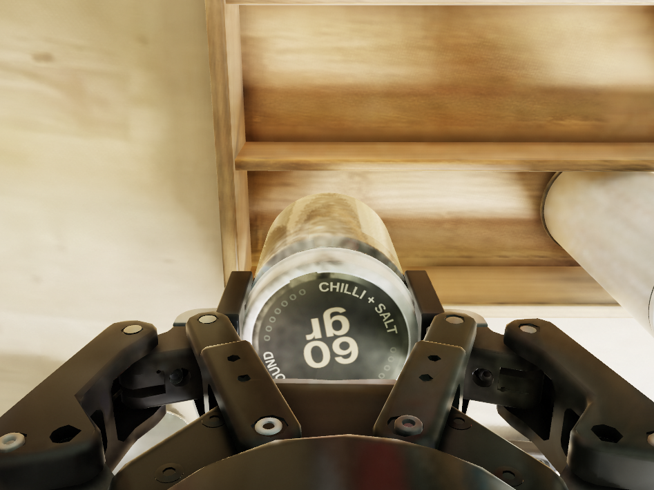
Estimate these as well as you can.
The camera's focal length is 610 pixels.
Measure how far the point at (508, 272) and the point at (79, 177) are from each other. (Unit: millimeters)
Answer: Best guess: 219mm.
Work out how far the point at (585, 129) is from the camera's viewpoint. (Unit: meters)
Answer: 0.285m, roughly.
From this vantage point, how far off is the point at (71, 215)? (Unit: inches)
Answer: That's 12.2in.
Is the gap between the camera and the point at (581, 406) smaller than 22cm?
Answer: yes
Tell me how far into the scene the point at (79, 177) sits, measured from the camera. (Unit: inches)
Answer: 11.9in, roughly.
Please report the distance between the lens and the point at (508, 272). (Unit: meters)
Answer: Approximately 0.303m.
